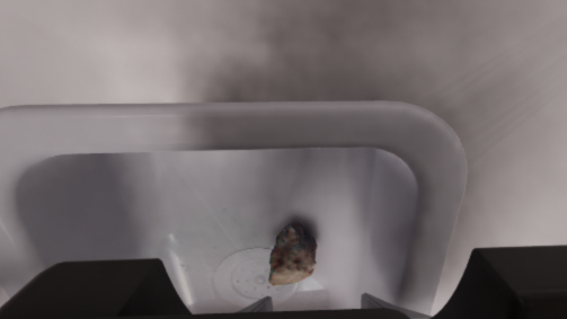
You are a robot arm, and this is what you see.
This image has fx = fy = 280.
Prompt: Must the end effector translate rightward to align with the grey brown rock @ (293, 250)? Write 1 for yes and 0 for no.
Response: 0

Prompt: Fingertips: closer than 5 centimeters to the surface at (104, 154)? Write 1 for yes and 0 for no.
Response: 0

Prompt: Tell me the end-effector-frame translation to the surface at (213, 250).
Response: left: 2.7 inches, down: 0.5 inches, forward: 1.9 inches

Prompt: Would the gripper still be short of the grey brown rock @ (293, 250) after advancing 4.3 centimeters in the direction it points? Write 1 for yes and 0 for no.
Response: 0

